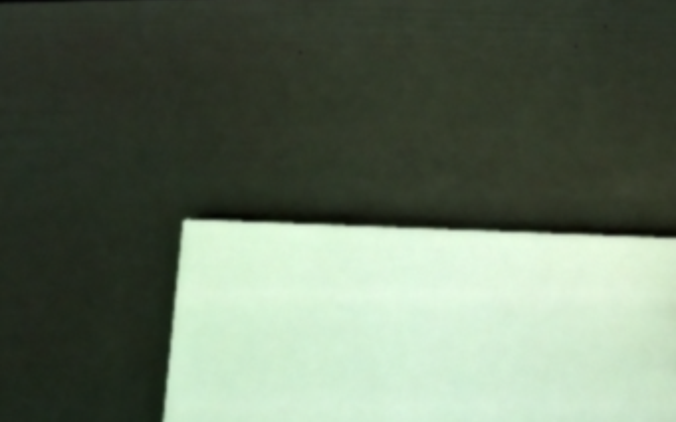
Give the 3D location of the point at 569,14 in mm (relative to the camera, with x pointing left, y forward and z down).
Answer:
(-74, 353, -63)

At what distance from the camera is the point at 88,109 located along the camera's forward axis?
0.355 metres

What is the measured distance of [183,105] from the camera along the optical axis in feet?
1.159

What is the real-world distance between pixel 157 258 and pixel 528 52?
133 millimetres

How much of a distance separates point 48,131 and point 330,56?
3.65 inches

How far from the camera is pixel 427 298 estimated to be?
32.3 centimetres

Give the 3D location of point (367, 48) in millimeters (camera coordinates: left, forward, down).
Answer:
(-10, 355, -52)

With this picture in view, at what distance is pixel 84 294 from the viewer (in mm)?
338

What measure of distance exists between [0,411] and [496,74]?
0.183 metres

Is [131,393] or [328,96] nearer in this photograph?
[131,393]

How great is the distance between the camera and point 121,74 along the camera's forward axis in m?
0.358

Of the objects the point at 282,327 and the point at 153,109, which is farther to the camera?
the point at 153,109

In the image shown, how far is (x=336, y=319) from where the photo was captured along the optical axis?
323mm

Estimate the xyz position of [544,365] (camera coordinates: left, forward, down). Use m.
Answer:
(-0.059, 0.315, 0.044)

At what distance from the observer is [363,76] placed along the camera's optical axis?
1.155 feet

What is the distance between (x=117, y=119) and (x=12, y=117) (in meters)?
0.034

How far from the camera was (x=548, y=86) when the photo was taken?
347 mm

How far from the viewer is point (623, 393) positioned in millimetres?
311

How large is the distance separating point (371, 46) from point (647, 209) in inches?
3.94

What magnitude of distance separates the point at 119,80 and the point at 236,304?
8.6cm
